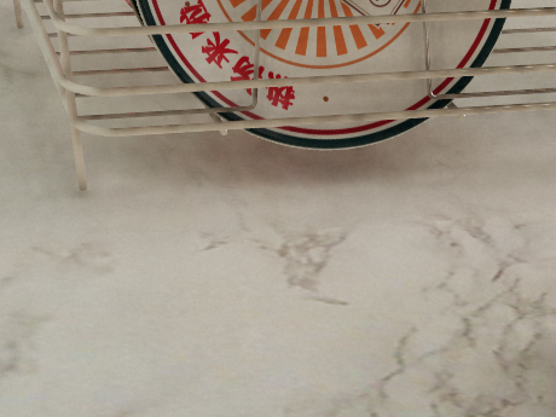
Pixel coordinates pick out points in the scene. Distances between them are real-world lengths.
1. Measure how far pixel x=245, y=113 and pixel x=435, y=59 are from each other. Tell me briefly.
Around 9.3 cm.
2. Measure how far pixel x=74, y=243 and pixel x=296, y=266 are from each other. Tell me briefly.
Around 9.4 cm.
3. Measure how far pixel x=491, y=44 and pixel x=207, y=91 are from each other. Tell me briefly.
Around 13.3 cm.
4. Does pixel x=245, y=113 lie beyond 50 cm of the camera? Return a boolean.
True
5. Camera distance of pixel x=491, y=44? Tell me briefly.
81.3 cm or so.
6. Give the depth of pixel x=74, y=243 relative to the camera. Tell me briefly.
73.9 cm from the camera.
